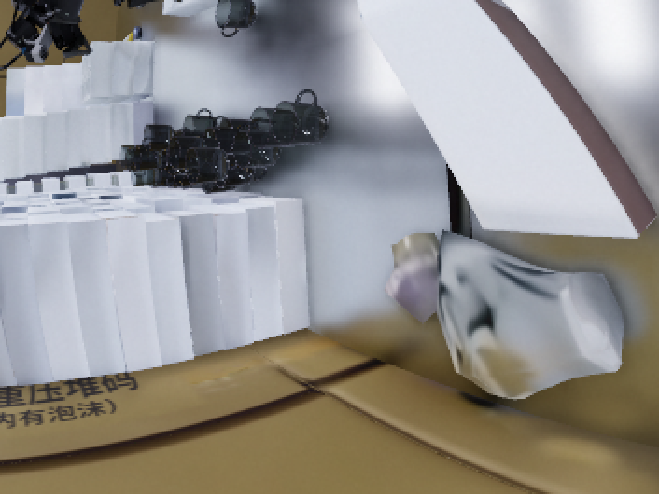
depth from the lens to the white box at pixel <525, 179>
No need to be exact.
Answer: 25cm
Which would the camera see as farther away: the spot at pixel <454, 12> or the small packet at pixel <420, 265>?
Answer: The small packet at pixel <420, 265>
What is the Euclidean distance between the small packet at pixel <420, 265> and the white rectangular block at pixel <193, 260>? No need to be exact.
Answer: 25cm
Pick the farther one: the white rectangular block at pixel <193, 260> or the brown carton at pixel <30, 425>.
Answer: The white rectangular block
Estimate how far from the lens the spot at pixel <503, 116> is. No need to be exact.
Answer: 25cm
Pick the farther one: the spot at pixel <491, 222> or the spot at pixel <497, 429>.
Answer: The spot at pixel <497, 429>
